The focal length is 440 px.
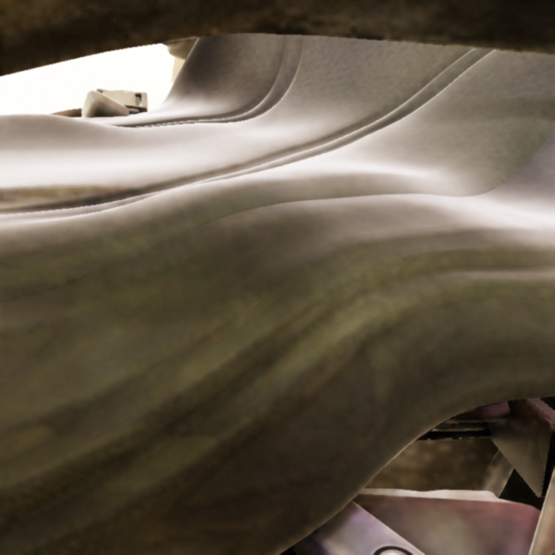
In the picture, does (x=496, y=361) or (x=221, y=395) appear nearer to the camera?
(x=221, y=395)

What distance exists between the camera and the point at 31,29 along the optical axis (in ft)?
0.24

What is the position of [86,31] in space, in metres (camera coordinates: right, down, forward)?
(-0.036, -0.046, 0.083)

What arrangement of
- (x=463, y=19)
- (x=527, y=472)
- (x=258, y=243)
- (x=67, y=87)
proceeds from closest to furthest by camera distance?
(x=258, y=243)
(x=527, y=472)
(x=463, y=19)
(x=67, y=87)

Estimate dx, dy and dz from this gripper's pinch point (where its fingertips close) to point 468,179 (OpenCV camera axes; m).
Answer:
(0.052, -0.081, 0.027)

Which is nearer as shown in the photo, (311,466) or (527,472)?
(311,466)

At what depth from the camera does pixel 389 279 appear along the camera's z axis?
3.33 inches

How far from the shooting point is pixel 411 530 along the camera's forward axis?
0.258ft

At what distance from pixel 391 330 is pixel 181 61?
54.6 cm

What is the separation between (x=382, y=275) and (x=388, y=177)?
6.8 cm

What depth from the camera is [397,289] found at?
0.08 metres

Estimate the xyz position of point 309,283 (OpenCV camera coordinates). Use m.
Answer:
(0.005, 0.001, 0.071)

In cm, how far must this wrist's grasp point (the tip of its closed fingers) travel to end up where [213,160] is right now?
10.3

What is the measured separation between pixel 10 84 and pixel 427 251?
1.839 feet

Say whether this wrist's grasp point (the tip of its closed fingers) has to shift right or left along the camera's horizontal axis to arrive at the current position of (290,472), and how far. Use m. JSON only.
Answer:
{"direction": "left", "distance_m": 0.029}

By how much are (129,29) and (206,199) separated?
0.134ft

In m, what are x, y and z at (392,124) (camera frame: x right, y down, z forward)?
(0.064, -0.085, 0.249)

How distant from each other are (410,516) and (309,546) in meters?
0.02

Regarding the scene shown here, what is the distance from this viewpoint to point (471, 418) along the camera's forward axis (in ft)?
0.45

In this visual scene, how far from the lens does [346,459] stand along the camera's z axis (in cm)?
6.4

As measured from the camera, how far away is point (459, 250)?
96 mm

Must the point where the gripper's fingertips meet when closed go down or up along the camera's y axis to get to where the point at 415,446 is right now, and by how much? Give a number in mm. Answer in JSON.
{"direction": "down", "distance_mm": 32}

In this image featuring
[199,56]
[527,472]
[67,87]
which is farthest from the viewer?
[67,87]

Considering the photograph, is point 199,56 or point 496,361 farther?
point 199,56

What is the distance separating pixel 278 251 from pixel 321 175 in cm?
5.3

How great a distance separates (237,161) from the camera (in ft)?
0.59

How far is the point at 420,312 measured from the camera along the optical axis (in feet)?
0.27
